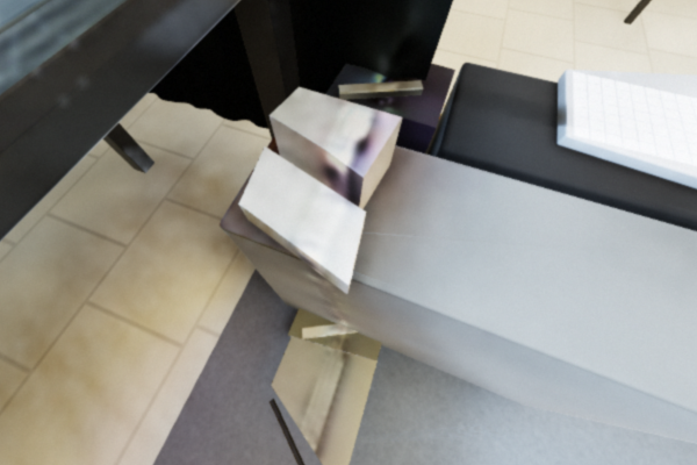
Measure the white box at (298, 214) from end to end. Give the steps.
Actual span: about 14.0 cm
Edge pixels: (248, 181), (356, 253)
Apparent span = sqrt((356 - 248)^2 + (253 - 181)^2) = 130 px
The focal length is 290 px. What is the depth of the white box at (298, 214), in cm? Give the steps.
Depth = focal length * actual span / apparent span = 290 * 14.0 / 130 = 31.2 cm
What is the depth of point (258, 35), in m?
0.358
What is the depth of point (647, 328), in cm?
28.1
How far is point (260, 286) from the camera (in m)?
0.796
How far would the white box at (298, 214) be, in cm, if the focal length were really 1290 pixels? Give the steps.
Depth = focal length * actual span / apparent span = 1290 * 14.0 / 130 = 138.9 cm
